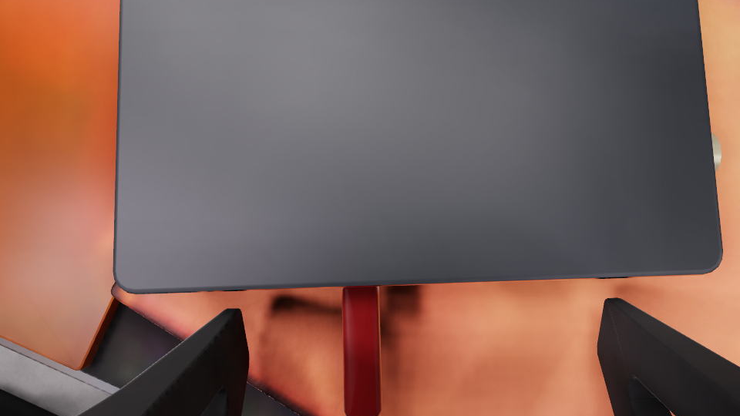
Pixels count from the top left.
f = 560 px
[INFO] pixel (626, 71) position wrt fingertips (cm; positive means right and down and forward): (+3, -5, +1)
[INFO] pixel (737, 334) offset from gripper (L/R) (cm; positive means right): +7
